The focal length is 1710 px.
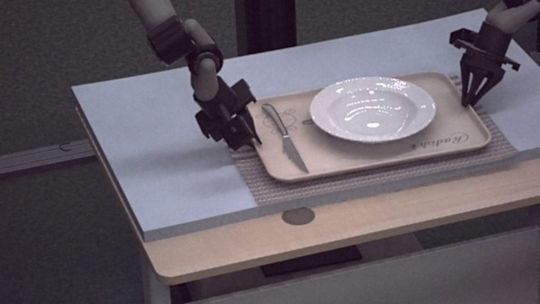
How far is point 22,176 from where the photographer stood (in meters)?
4.06

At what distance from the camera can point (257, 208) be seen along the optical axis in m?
2.70

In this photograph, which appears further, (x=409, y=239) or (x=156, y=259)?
(x=409, y=239)

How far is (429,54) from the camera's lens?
3113 mm

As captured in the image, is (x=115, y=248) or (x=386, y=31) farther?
(x=115, y=248)

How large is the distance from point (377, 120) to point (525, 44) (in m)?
1.74

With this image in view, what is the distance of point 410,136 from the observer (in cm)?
284.5

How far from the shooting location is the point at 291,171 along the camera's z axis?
2.77 m

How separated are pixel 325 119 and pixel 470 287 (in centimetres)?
45.5

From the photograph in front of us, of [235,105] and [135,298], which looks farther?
[135,298]

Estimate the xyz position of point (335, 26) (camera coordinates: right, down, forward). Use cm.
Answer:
(17.7, -34.1, 465.8)

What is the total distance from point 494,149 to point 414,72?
0.985 feet

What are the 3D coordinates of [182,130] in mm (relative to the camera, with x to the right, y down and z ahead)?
(-149, -36, 2914)

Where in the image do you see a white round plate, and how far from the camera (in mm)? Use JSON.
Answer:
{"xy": [364, 105], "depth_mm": 2918}

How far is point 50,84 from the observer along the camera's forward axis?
4.44 meters

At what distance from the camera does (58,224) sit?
386.9cm

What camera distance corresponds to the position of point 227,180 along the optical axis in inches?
109.09

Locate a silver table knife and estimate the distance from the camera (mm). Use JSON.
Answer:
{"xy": [291, 150], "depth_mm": 2813}

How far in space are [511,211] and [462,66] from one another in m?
1.00
